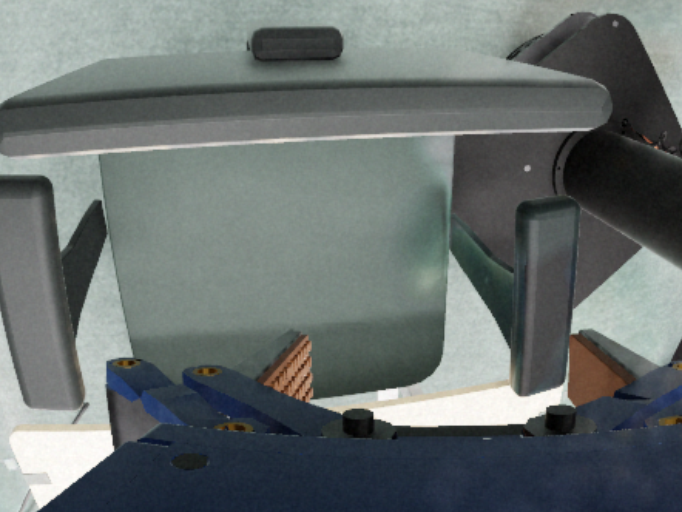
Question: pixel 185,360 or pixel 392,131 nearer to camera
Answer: pixel 392,131

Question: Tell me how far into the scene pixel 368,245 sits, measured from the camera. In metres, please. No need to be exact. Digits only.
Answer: 0.83

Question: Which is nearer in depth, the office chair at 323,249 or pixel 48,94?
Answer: pixel 48,94

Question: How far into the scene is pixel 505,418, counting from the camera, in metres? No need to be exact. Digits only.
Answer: 0.82

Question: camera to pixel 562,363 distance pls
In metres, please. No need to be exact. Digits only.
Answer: 0.67

